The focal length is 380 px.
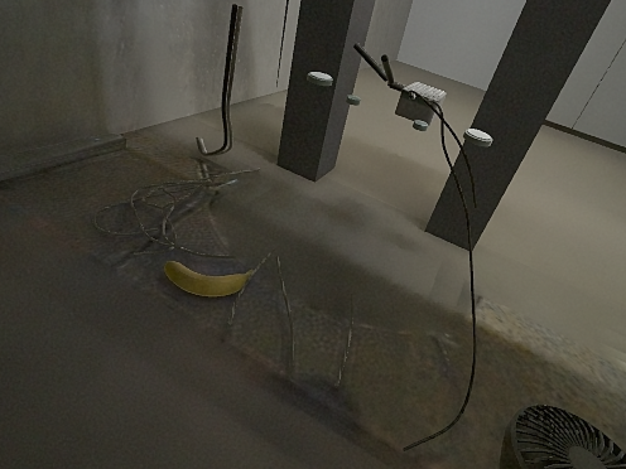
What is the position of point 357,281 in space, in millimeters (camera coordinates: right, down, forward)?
(102, 106, 845)

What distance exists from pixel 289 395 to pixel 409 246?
53.1 cm

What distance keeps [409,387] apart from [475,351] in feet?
0.430

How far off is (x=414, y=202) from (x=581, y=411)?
693mm

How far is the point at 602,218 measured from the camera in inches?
53.91

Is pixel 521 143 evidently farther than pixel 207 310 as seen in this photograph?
Yes

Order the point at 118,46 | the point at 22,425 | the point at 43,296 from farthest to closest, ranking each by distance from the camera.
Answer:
the point at 118,46 → the point at 43,296 → the point at 22,425

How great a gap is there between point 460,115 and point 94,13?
181.7cm

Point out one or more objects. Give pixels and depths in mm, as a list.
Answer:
- yellow toy banana [174,270]: 731 mm

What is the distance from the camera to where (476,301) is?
86.2 cm

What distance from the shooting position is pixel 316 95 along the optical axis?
103.0 centimetres

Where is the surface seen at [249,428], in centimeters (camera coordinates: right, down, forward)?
(-9.0, 27.8, 55.8)

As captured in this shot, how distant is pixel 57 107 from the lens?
984mm

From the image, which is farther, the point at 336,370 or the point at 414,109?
the point at 414,109

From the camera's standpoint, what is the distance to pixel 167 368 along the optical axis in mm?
609

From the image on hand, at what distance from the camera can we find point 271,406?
0.588 metres

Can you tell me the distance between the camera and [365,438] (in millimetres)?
572

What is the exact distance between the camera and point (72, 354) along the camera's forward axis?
1.978 ft
